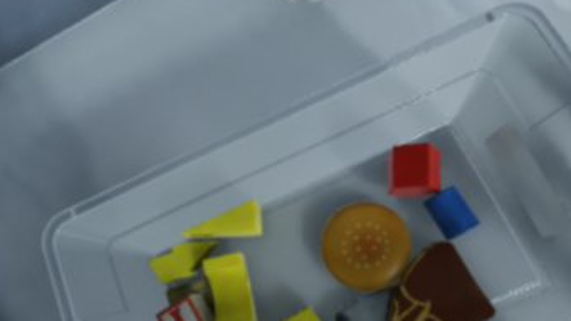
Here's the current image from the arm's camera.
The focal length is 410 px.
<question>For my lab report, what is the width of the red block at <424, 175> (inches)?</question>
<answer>Approx. 1.5in</answer>
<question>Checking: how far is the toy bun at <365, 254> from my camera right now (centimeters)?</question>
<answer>Approx. 31.3cm</answer>
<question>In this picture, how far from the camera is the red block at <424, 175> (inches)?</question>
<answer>Approx. 11.7in</answer>
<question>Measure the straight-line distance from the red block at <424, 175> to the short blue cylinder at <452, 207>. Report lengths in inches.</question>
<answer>Approx. 1.3in</answer>
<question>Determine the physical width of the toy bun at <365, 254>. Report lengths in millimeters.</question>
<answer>Approx. 69mm</answer>
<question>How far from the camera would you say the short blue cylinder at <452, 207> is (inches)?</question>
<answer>Approx. 11.9in</answer>
